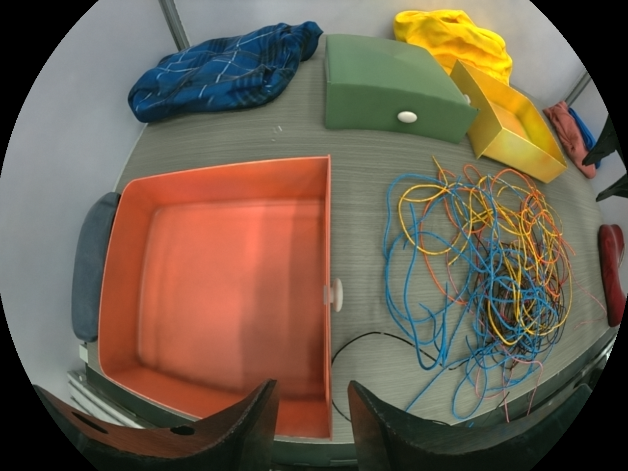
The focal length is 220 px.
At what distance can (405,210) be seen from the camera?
21.0 centimetres

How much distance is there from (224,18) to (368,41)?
368 millimetres

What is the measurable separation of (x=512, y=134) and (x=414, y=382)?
1.003 feet

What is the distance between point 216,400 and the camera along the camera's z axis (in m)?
0.125

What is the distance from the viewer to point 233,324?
172 mm

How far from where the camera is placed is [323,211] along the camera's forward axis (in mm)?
202

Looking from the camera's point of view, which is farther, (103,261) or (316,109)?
(316,109)

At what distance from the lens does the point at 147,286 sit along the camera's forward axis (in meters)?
0.182

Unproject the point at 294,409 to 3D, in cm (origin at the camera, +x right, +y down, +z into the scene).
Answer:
(-1.4, 12.8, 12.6)

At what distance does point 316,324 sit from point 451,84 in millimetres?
324

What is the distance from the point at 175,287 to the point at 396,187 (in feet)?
0.814

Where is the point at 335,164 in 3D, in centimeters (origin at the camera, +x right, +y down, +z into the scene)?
(2.3, -7.6, 22.8)

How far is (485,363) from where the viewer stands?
0.502 ft

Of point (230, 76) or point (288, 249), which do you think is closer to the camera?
point (288, 249)

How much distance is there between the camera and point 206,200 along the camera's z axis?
0.203 meters

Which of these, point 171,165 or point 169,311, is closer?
point 169,311

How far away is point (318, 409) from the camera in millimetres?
127
